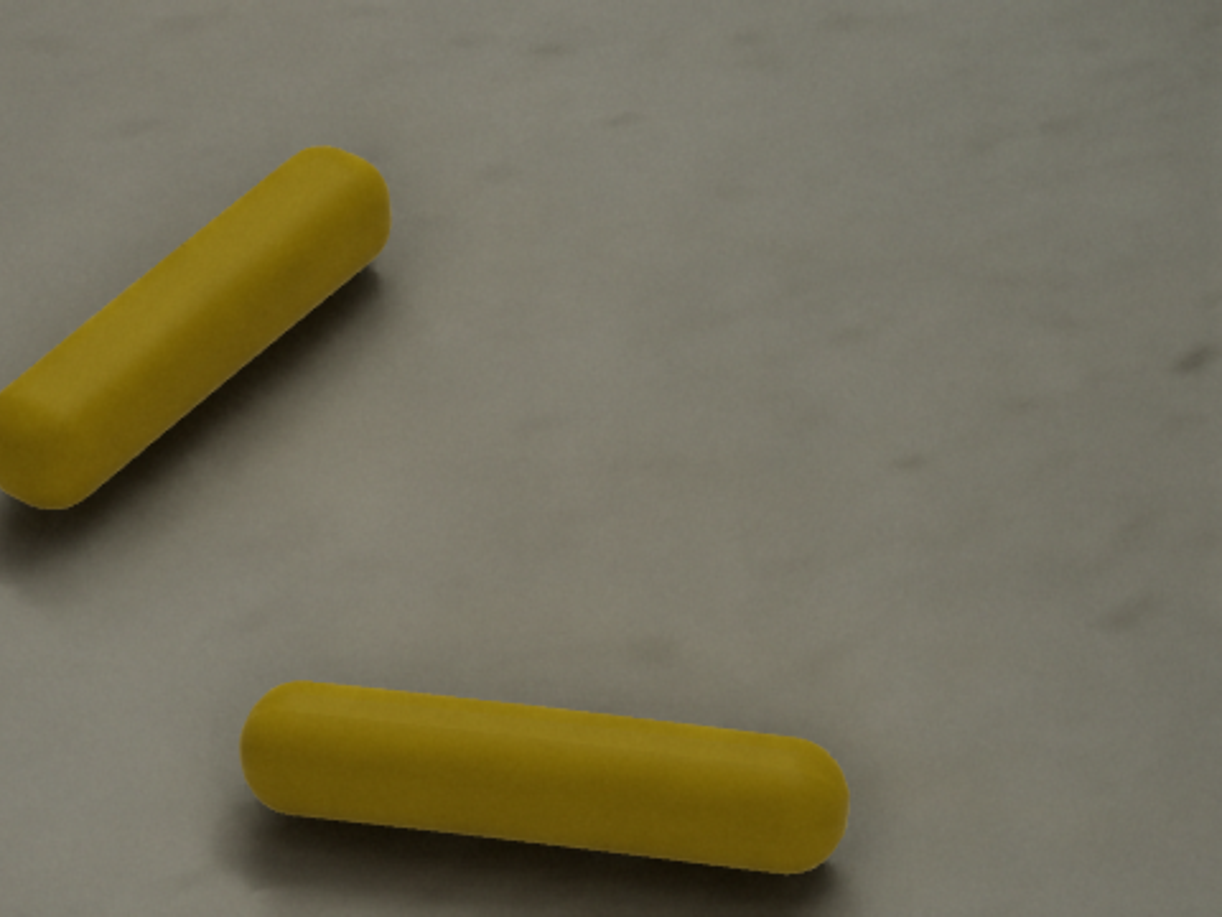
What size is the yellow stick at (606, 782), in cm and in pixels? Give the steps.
True size ≈ 5.3 cm
Endpoints: (239, 739), (849, 812)
Size in the image = √((849 − 239)² + (812 − 739)²) = 614 px
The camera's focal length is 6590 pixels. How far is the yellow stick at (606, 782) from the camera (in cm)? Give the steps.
Depth = focal length × true size / size in the image = 6590 × 5.3 / 614 = 56.9 cm
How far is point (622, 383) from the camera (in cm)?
61.0
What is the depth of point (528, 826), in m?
0.558
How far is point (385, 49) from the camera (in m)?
0.651
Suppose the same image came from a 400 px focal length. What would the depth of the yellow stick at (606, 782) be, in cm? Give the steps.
Depth = focal length × true size / size in the image = 400 × 5.3 / 614 = 3.5 cm
